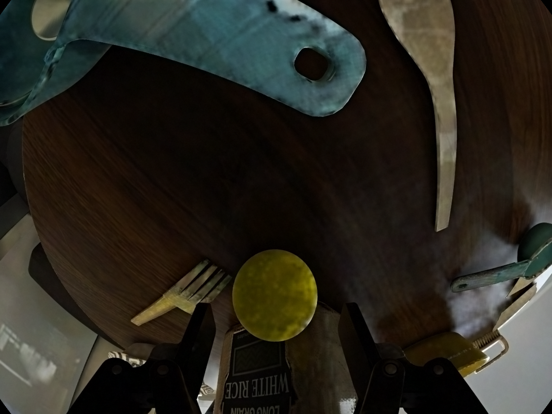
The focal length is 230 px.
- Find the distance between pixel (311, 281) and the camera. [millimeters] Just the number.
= 107
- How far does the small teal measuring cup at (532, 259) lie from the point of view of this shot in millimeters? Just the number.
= 108
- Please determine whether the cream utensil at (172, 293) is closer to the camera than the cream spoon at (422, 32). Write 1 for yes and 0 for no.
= 0
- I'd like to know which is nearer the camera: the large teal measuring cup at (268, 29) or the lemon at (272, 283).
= large teal measuring cup
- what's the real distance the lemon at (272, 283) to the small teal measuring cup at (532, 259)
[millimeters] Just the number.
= 226
